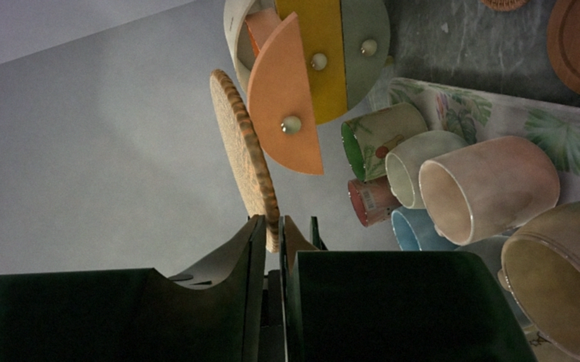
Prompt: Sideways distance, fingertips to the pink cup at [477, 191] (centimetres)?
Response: right 16.7 cm

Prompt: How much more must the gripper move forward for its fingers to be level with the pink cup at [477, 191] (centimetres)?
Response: 7.7 cm

